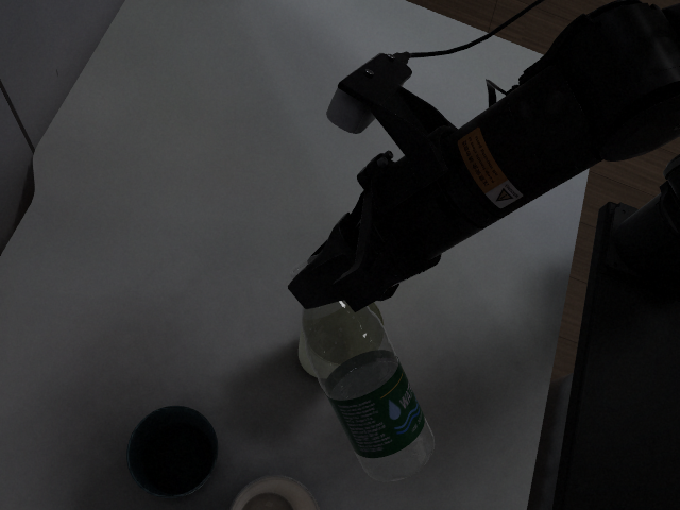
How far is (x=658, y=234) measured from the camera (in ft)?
2.158

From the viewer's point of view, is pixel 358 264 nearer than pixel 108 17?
Yes

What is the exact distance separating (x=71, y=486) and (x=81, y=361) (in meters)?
0.114

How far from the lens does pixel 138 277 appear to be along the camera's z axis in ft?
2.197

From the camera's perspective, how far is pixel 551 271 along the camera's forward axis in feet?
2.495

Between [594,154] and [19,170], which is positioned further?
[19,170]

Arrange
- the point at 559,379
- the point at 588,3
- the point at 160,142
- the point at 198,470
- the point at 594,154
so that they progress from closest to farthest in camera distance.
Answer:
1. the point at 594,154
2. the point at 198,470
3. the point at 160,142
4. the point at 559,379
5. the point at 588,3

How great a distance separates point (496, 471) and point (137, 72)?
1.948ft

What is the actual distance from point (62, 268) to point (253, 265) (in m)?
0.193

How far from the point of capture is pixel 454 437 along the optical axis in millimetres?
670

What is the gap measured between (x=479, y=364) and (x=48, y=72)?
1.793 feet

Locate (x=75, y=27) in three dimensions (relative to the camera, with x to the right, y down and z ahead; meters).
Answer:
(-0.281, -0.242, 0.691)

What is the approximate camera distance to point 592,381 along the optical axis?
0.675 metres

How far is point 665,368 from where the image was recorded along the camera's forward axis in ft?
2.283

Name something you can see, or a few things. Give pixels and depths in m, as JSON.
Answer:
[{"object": "teal cup", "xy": [183, 459], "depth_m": 0.613}]

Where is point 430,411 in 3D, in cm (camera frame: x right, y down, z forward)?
(9.4, 16.3, 67.5)

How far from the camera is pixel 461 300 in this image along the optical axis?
0.726m

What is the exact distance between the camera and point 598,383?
2.217ft
